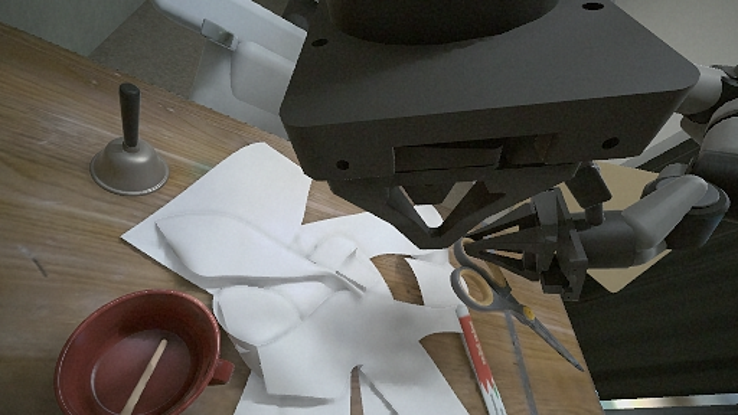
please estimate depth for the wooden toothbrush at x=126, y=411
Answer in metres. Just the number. 0.193
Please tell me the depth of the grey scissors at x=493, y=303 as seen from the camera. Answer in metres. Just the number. 0.301
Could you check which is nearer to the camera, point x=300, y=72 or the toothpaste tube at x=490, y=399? point x=300, y=72
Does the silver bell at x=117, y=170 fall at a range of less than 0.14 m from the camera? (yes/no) no
